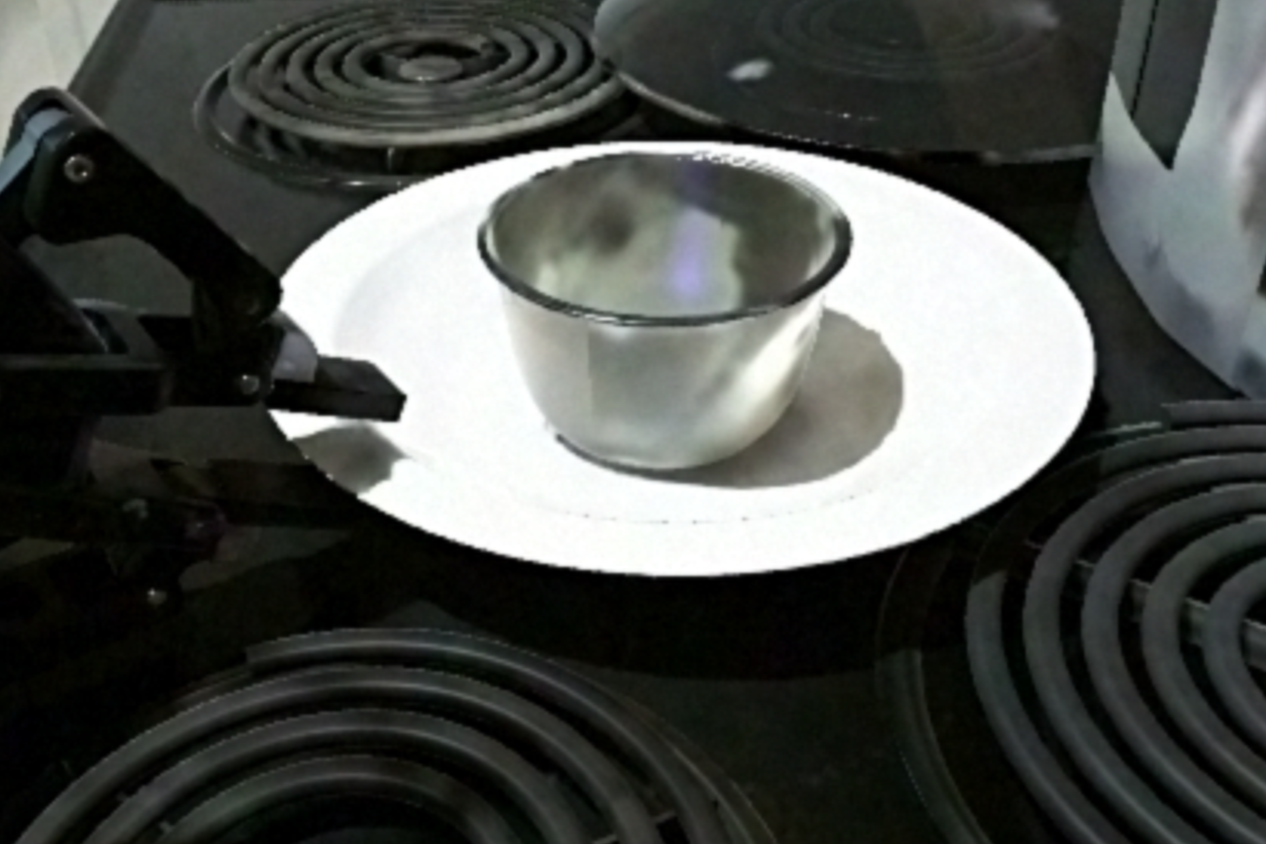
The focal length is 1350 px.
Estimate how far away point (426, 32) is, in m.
0.65
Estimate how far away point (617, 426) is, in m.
0.36
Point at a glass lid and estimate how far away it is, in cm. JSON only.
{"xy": [759, 29], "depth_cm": 55.2}
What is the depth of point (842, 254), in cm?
35.5
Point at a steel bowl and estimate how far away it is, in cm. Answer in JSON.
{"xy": [676, 257], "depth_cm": 42.4}
